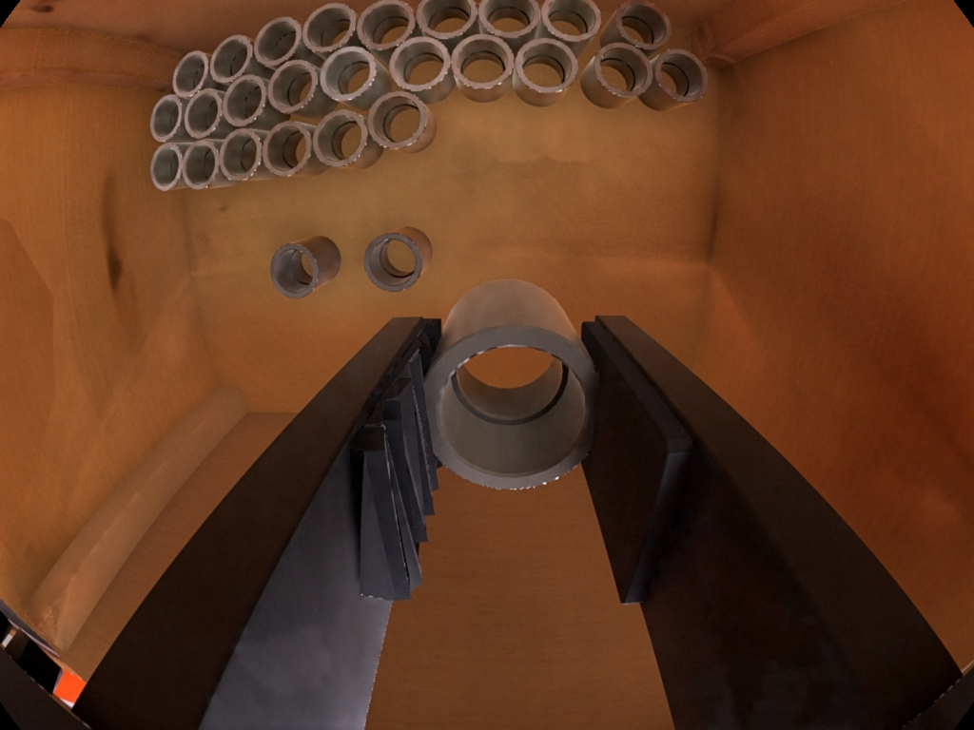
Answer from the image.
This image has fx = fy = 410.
teleop here, will the grey pipe fitting at [478, 433] fit between the pads at 1.3 centimetres open?
No.

Let me know the depth of the grey pipe fitting at [478, 433]. A rough figure will do.
~8 centimetres.

